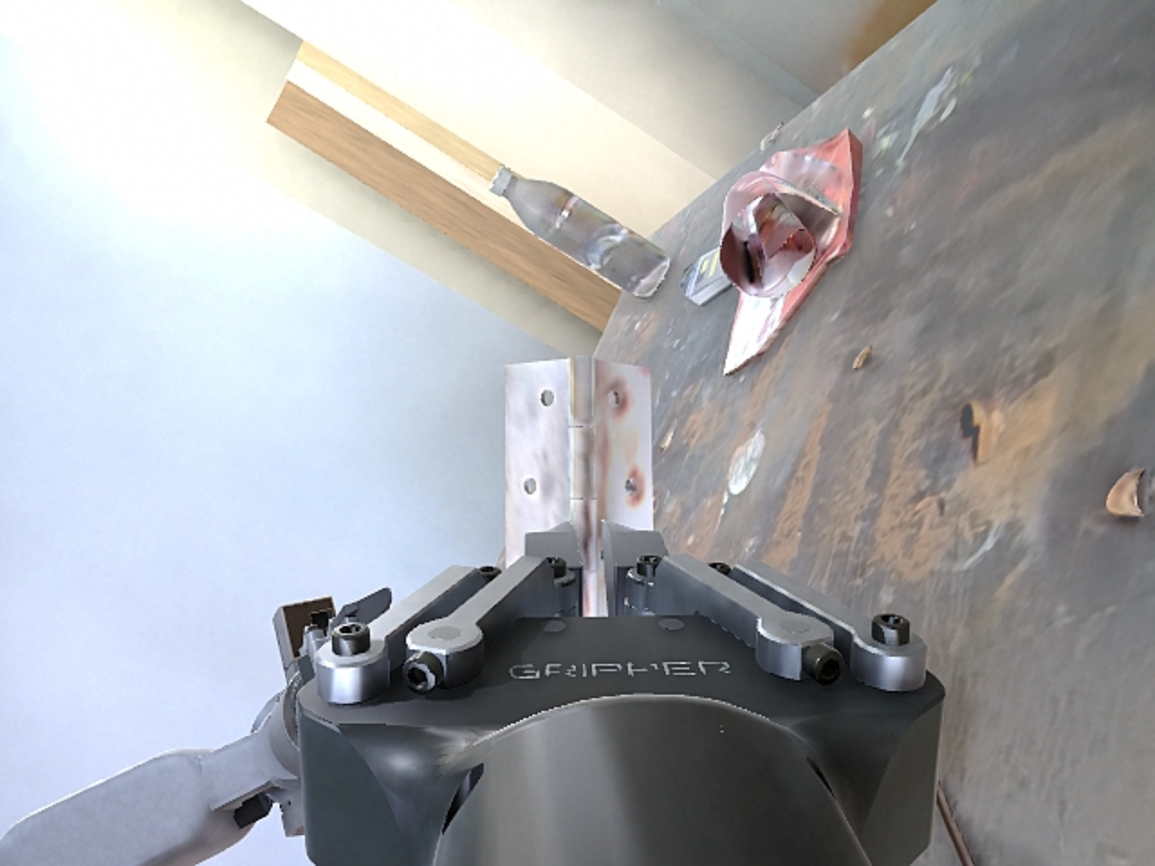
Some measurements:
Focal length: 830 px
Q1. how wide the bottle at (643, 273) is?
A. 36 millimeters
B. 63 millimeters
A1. B. 63 millimeters

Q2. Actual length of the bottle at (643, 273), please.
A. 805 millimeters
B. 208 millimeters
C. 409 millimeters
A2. B. 208 millimeters

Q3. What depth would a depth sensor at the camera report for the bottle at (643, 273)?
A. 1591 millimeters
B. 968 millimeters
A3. B. 968 millimeters

